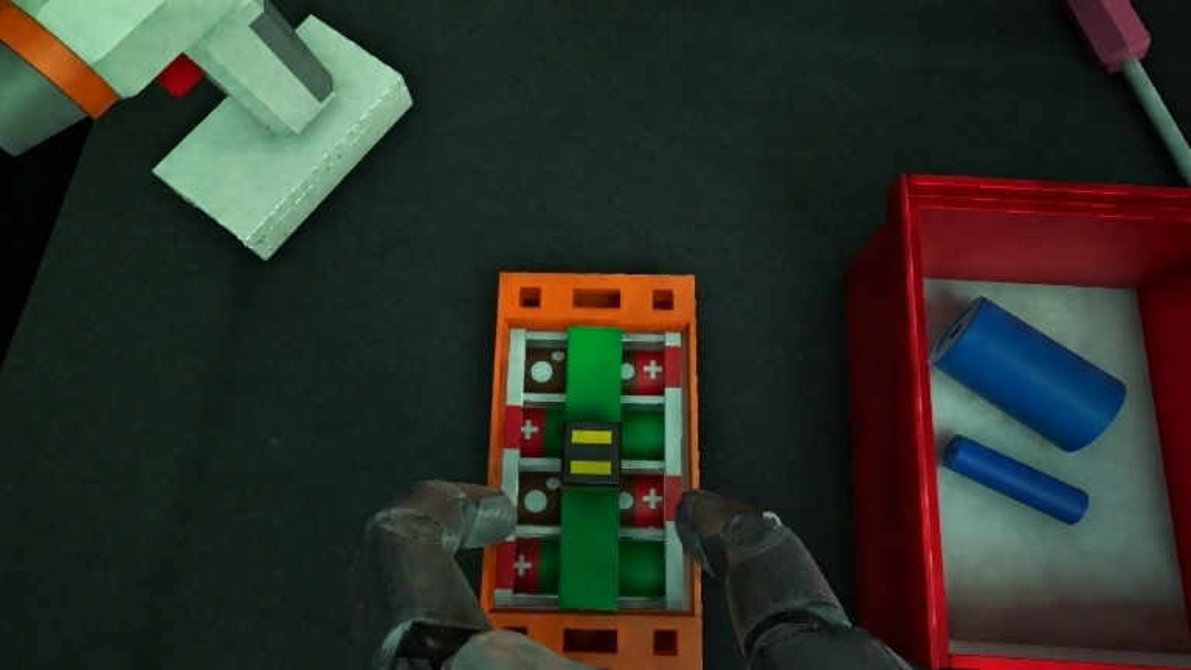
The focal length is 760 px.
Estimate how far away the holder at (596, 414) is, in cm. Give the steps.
Physical size ≈ 9.9 cm
Edges: (587, 609), (592, 327)
Size in the image = sqrt((592 - 587)^2 + (609 - 327)^2) = 282 px
Depth = focal length * physical size / size in the image = 760 * 9.9 / 282 = 26.7 cm
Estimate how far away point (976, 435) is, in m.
0.301
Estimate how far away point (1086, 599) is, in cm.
28.3
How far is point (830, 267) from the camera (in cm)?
32.8
